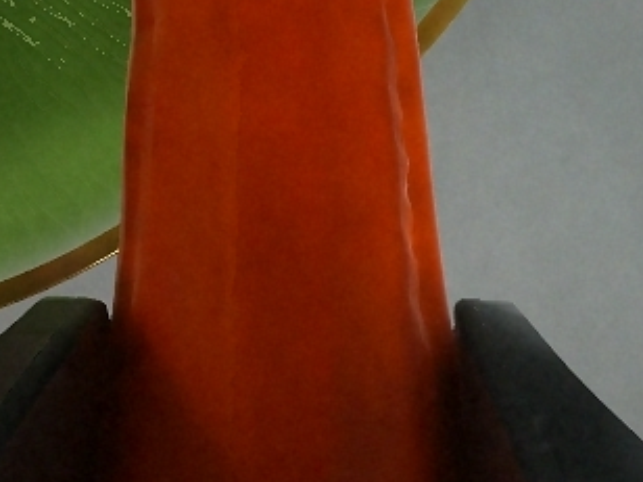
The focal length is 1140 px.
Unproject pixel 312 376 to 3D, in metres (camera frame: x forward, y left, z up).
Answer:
(0.090, 0.001, -0.011)

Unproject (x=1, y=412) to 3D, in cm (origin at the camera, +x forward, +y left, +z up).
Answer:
(8.4, 2.4, -1.3)

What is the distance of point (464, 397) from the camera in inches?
3.76

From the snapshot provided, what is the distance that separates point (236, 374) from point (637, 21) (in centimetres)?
14.3

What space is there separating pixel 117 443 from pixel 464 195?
113mm

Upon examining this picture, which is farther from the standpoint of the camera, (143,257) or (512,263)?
(512,263)

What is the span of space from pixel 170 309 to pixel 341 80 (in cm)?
2.5

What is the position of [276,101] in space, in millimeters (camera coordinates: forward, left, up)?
(97, 4, 12)

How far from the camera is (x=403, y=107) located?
103 mm

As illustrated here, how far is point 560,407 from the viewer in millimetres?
84

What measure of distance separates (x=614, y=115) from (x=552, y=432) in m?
0.14

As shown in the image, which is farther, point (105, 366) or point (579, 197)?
point (579, 197)

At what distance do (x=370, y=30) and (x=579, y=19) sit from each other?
0.12 metres

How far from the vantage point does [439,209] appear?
20.2 cm

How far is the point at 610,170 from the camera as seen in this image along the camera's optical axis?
0.666 ft

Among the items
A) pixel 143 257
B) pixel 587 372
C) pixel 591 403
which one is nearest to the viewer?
pixel 591 403

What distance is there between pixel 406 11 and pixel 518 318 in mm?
30

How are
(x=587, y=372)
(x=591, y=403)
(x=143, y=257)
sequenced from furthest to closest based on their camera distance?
(x=587, y=372) > (x=143, y=257) > (x=591, y=403)

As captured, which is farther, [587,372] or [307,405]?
[587,372]

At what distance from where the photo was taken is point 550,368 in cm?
9.0

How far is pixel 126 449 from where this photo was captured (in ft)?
0.33

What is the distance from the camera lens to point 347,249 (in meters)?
0.09

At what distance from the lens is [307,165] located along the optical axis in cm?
9.5
